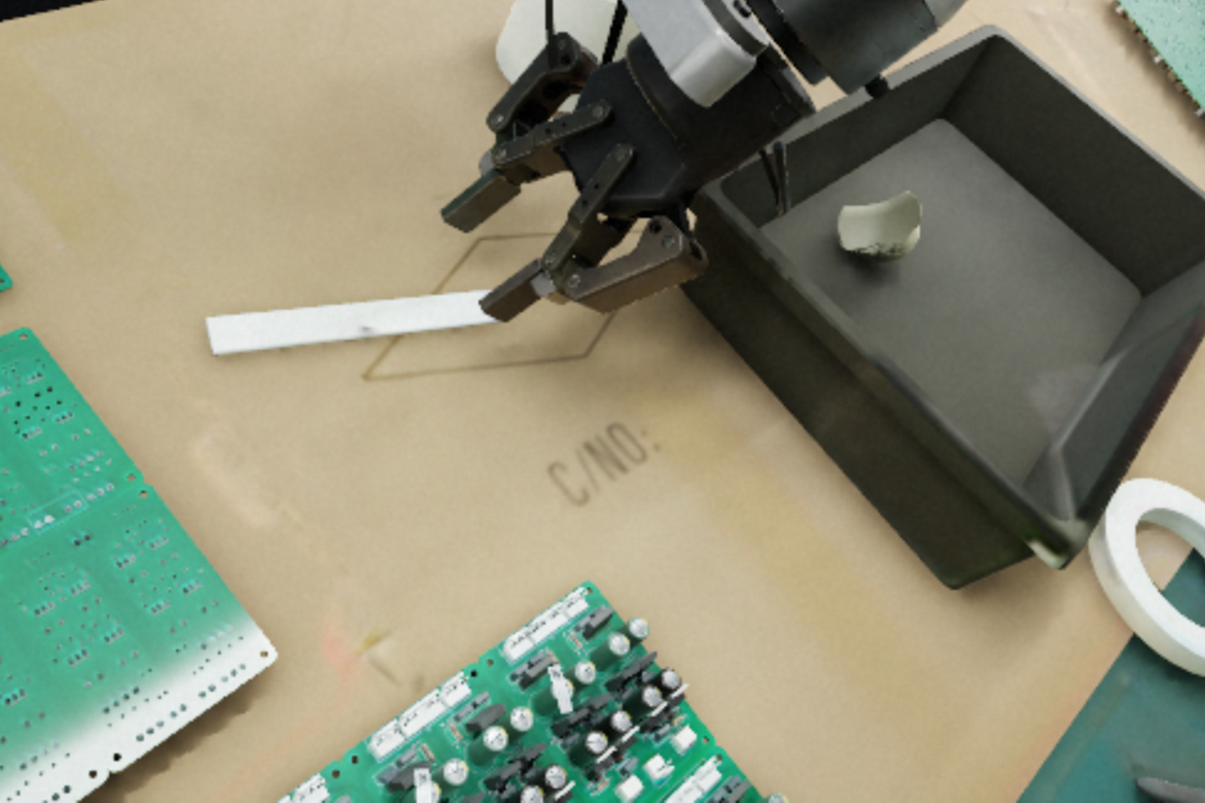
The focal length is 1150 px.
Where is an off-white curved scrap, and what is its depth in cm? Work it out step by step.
Position in the image: (896, 229)
Opposite edges: (838, 241), (919, 221)
Apparent size = √((919 − 838)² + (241 − 221)²) = 83 px
True size ≈ 5.3 cm
Distance = focal length × true size / apparent size = 1150 × 5.3 / 83 = 73.4 cm
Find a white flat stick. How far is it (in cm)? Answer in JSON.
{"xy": [229, 338], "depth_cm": 52.8}
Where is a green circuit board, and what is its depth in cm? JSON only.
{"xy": [1203, 55], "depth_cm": 107.6}
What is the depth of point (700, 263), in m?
0.50
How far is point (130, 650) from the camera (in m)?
0.41
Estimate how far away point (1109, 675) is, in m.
0.60
